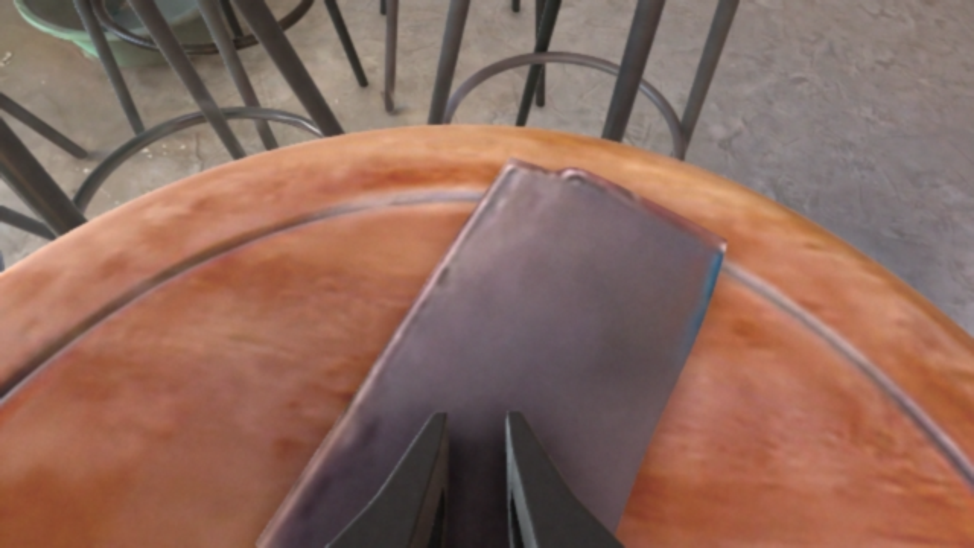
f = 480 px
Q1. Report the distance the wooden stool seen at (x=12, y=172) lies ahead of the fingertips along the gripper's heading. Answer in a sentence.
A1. Moving straight along its axis, the tool tip reaches the level of the wooden stool seen at (x=12, y=172) after 26.3cm.

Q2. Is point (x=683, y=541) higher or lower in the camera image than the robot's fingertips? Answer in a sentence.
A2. In the camera image, point (x=683, y=541) appears lower than the robot's fingertips.

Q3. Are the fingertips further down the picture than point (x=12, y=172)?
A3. Yes.

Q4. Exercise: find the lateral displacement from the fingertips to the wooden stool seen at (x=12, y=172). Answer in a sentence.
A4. Lining my fingers up with the wooden stool seen at (x=12, y=172) takes a sideways move of 33.4cm to the left.

